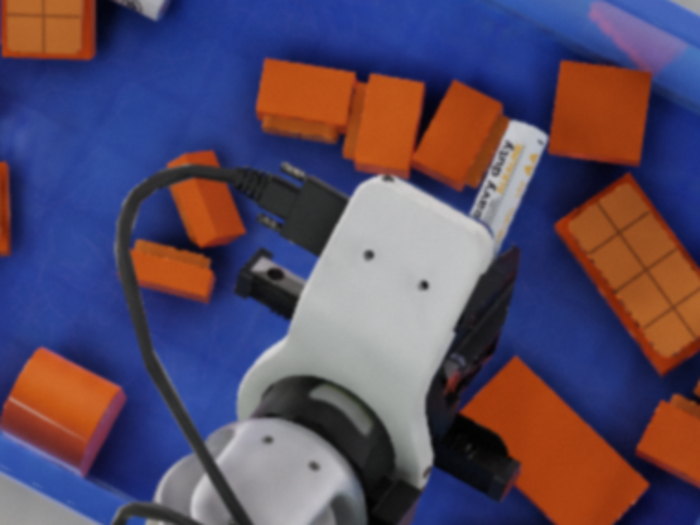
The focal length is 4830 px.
<question>How far is the battery at (516,174) from the long orange brick at (35,15), in meters? Leave out the unit.</question>
<answer>0.18</answer>
<question>How far is the surface at (116,4) from the orange half round block at (76,426), in meters? Leave out the unit.</question>
<answer>0.16</answer>
<question>How far is the surface at (610,358) from the surface at (562,105), in meters? Leave out the unit.</question>
<answer>0.09</answer>
<question>How far is the surface at (65,76) from the surface at (8,85), in meters? Leave out the unit.</question>
<answer>0.02</answer>
<question>How far is the surface at (63,210) from the surface at (446,385), in meters? Leave out the unit.</question>
<answer>0.19</answer>
<question>Checking: how far is the orange half round block at (76,426) from my camera right now, in meters? Leave out the unit.</question>
<answer>1.64</answer>
